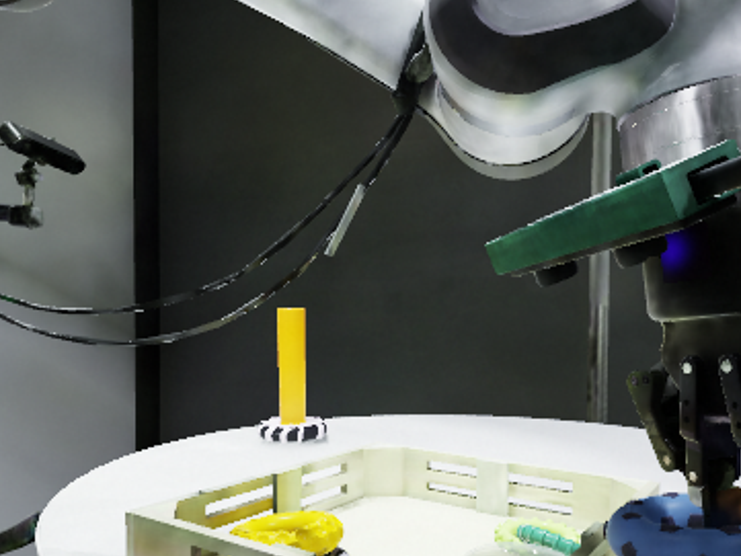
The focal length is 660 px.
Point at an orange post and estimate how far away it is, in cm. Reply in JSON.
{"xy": [294, 425], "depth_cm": 94.1}
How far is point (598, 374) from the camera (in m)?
1.58
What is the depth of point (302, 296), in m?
1.96
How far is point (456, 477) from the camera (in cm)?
62.6
